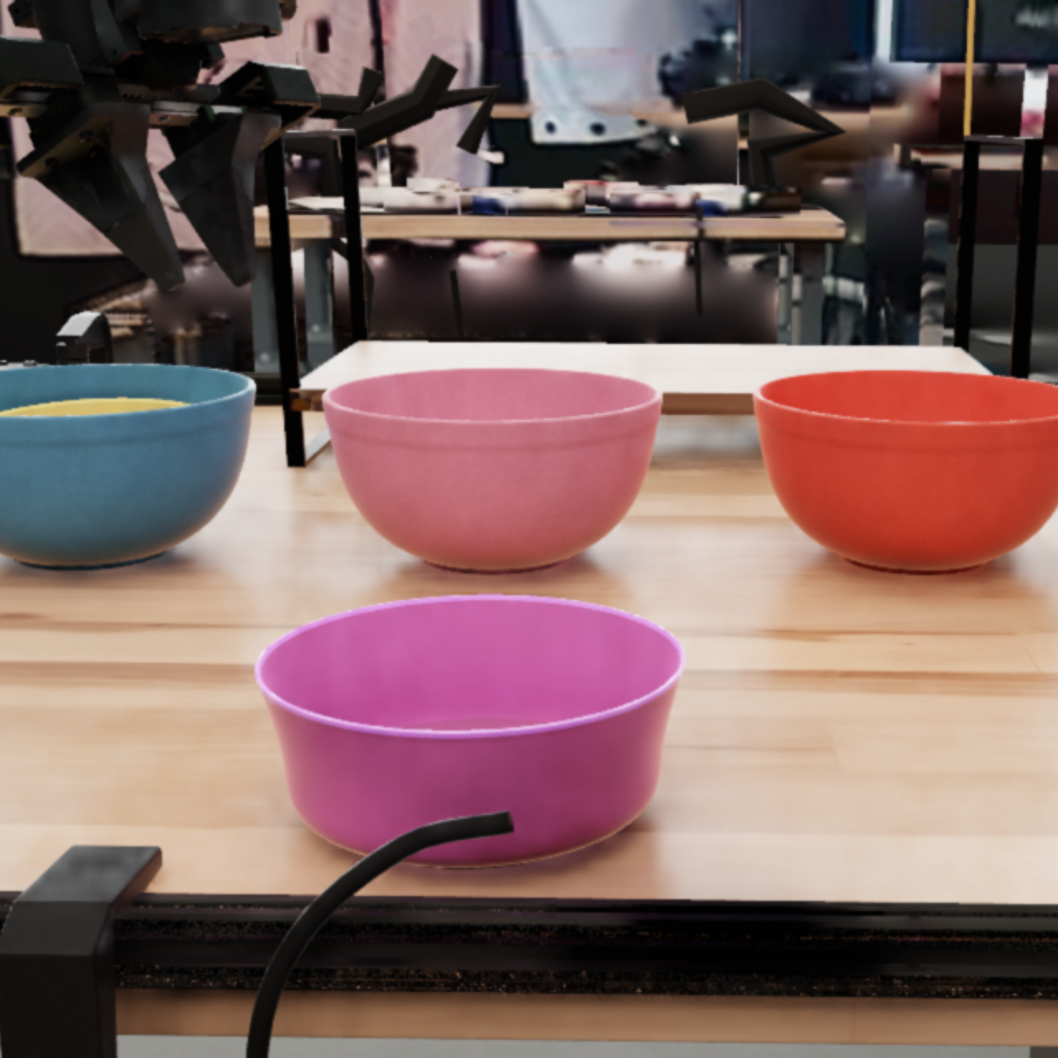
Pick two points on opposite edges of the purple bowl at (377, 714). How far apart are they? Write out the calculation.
True size ≈ 10.2 cm
Edge pixels: (274, 732), (666, 732)
Apparent size = 666 - 274 = 392 px
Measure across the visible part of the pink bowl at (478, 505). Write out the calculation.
True size ≈ 12.9 cm
Edge pixels: (339, 471), (647, 471)
Apparent size = 647 - 339 = 308 px
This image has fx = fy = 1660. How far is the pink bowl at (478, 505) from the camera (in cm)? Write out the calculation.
Depth = focal length × true size / apparent size = 1660 × 12.9 / 308 = 69.5 cm
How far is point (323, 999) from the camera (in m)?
0.420
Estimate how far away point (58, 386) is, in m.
0.784
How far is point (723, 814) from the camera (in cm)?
46.9
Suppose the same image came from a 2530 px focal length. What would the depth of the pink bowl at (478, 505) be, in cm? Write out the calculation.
Depth = focal length × true size / apparent size = 2530 × 12.9 / 308 = 106.0 cm
